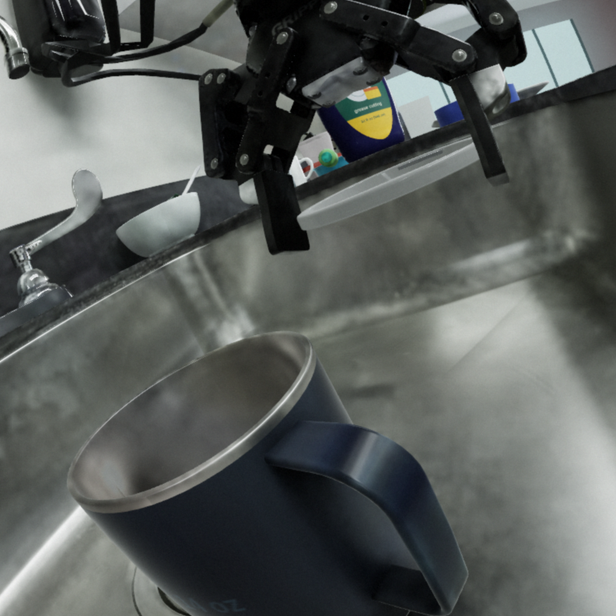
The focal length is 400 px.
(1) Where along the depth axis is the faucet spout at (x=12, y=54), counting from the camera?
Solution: 0.213 m.
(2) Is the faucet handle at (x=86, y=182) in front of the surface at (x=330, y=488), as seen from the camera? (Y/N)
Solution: N.
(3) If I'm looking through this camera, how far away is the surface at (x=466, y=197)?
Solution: 0.324 m.
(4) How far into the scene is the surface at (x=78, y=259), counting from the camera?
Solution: 0.420 m.
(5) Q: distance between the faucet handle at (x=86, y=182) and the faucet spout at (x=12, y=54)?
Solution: 0.146 m.
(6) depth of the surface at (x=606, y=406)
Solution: 0.148 m.
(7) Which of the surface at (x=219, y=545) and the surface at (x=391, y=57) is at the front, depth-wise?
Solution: The surface at (x=219, y=545).
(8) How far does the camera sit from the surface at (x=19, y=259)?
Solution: 0.291 m.
